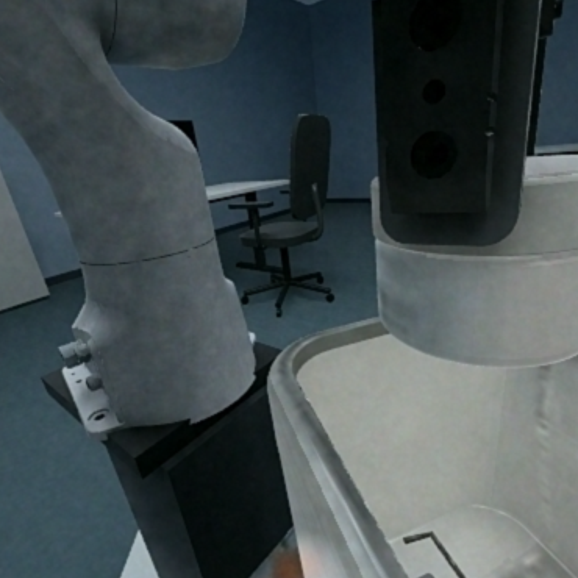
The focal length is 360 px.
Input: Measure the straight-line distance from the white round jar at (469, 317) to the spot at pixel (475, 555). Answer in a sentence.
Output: It comes to 20 cm.
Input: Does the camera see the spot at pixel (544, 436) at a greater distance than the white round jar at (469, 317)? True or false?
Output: true
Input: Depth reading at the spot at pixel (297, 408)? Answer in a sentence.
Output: That's 10 cm.
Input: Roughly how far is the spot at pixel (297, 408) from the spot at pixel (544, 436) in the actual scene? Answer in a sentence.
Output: I'd say 15 cm.
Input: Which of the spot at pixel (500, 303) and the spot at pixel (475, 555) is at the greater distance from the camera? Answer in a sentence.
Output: The spot at pixel (475, 555) is farther.
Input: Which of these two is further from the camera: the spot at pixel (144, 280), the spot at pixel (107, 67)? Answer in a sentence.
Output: The spot at pixel (144, 280) is more distant.
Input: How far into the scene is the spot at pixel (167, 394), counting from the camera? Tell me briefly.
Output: 30 cm.
